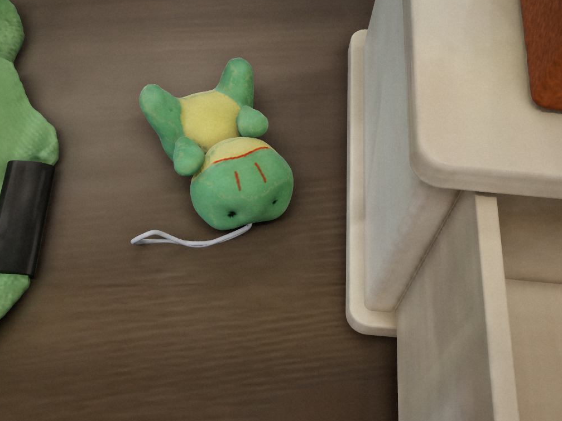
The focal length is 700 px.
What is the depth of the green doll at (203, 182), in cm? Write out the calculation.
Real span ≈ 5.9 cm
Endpoints: (177, 98), (222, 241)
Span in pixels = √((222 - 177)² + (241 - 98)²) = 150 px
Depth = focal length · real span / span in pixels = 700 · 5.9 / 150 = 27.5 cm
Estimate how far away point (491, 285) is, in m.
0.166
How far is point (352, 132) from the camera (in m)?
0.297
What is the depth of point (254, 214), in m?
0.266
